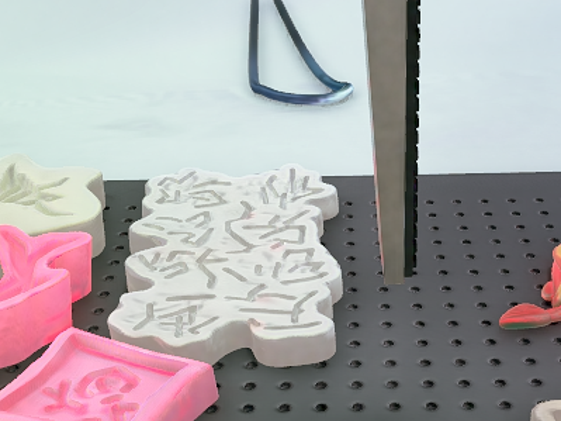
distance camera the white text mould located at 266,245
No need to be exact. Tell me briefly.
Roughly 48 cm from the viewpoint.
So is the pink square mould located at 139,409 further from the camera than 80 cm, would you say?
Nope.
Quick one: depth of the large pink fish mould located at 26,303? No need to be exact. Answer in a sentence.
Its depth is about 43 cm.
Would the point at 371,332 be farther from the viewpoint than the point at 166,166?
Nope.
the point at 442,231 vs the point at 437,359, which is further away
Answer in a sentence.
The point at 442,231 is the farther one.
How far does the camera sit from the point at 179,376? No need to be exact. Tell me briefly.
Estimated at 40 cm.
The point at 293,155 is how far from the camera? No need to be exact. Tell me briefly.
Maybe 60 cm.
